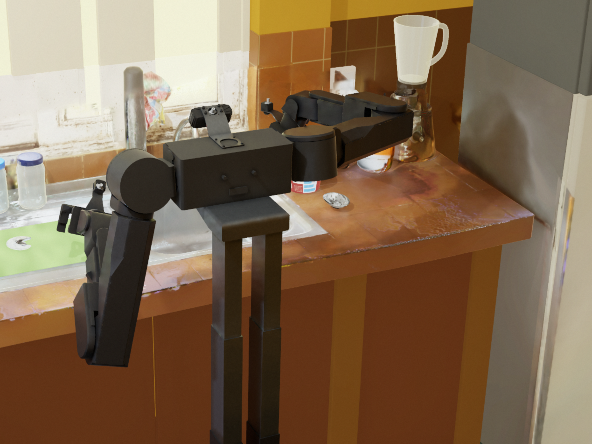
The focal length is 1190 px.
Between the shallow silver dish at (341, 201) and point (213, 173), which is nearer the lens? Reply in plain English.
Of the two, point (213, 173) and the shallow silver dish at (341, 201), the one nearest the camera is point (213, 173).
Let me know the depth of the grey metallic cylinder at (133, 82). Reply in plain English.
The distance between the lens and the grey metallic cylinder at (133, 82) is 10.4 feet.
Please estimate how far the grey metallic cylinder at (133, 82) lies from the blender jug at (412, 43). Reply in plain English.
Going straight from the grey metallic cylinder at (133, 82) to the blender jug at (412, 43) covers 2.7 feet.
